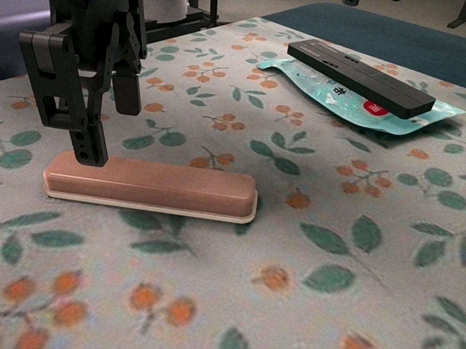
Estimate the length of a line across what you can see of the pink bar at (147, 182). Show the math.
Real size ≈ 18.9 cm
Endpoints: (45, 168), (254, 197)
Size in pixels = √((254 − 45)² + (197 − 168)²) = 211 px
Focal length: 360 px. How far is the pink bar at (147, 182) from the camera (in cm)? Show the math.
Distance from the camera = focal length × real size / size in pixels = 360 × 18.9 / 211 = 32.2 cm
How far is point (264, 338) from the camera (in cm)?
24.6
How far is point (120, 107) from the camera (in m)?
0.335
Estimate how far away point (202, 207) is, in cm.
32.2
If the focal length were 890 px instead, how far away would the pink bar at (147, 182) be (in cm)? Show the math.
Distance from the camera = focal length × real size / size in pixels = 890 × 18.9 / 211 = 79.7 cm
